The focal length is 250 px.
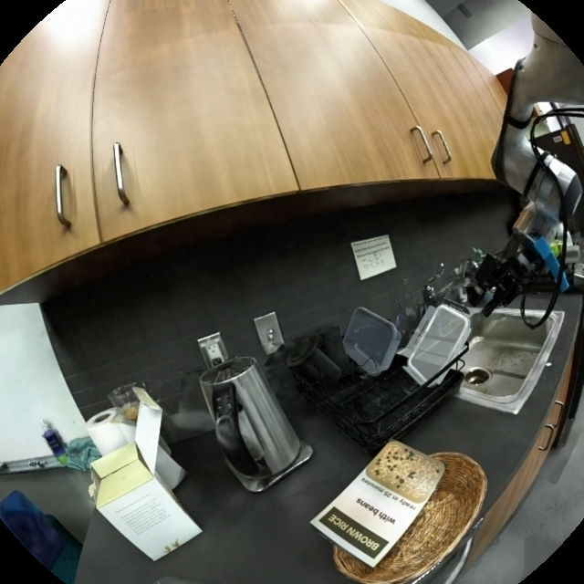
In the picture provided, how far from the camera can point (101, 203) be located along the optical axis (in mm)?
304

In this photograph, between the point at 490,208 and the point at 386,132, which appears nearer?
the point at 386,132

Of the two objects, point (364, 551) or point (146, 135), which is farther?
point (146, 135)

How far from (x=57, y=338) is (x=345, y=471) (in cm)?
78.2

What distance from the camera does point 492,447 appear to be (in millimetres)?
283

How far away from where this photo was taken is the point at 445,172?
59.9 centimetres

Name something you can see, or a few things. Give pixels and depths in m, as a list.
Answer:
- dark grey cylinder (313, 356): 0.603 m
- cabinet door (157, 145): 0.333 m
- container lid (431, 355): 0.507 m

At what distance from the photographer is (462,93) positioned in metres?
0.729

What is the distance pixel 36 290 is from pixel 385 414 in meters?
0.719

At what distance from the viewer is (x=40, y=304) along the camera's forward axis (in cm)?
46.3

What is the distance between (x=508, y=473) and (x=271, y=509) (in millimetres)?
399

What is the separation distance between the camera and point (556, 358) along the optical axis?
37.0 cm

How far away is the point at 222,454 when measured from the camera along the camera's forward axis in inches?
20.40

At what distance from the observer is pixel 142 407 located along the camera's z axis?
380 millimetres

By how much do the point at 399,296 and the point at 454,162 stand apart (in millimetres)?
520

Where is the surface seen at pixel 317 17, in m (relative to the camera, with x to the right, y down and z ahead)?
(0.078, -0.850, 0.455)

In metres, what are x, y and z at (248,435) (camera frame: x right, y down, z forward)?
(-0.074, 0.244, 0.381)

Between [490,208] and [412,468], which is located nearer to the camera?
[412,468]
